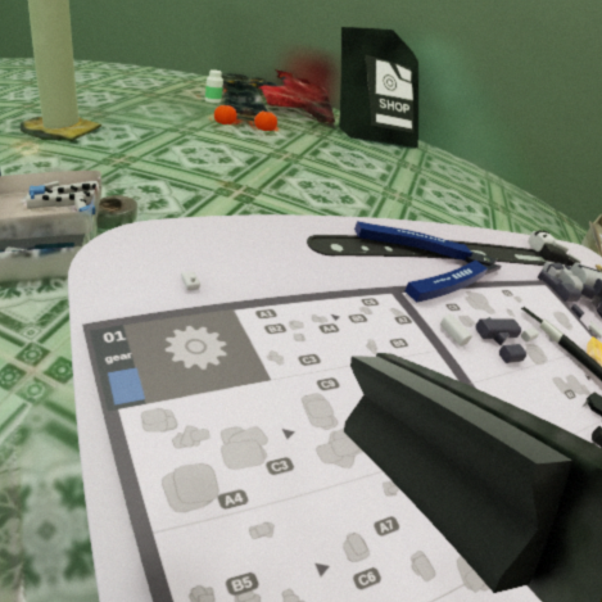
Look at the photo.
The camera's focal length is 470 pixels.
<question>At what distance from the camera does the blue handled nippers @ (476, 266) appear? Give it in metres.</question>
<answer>around 0.341 m</answer>
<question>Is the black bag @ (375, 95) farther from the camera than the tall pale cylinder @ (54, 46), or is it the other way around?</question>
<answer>the black bag</answer>
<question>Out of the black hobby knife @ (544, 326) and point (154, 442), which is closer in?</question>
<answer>point (154, 442)</answer>
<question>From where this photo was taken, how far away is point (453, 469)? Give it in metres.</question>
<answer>around 0.076 m</answer>
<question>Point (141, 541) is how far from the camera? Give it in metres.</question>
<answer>around 0.134 m</answer>
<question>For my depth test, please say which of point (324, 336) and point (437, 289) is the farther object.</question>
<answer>point (437, 289)</answer>
